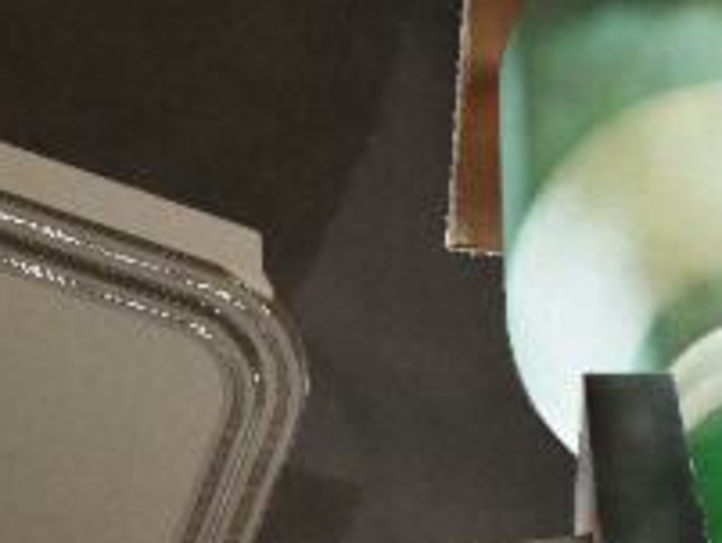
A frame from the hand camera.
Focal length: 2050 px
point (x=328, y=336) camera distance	17.5 in
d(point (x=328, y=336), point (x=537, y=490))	2.3 in
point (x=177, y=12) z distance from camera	16.6 in
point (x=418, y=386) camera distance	17.6 in
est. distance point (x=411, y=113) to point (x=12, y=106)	3.2 in
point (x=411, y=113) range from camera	16.8 in
